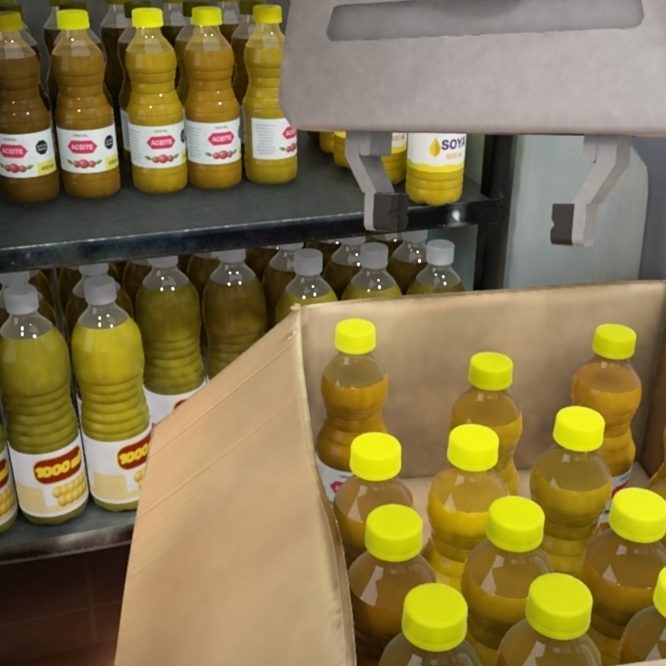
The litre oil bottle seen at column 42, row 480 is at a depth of 40.8 inches.
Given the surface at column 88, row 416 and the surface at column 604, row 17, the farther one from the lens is the surface at column 88, row 416.
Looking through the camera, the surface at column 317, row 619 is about 18.6 inches away.
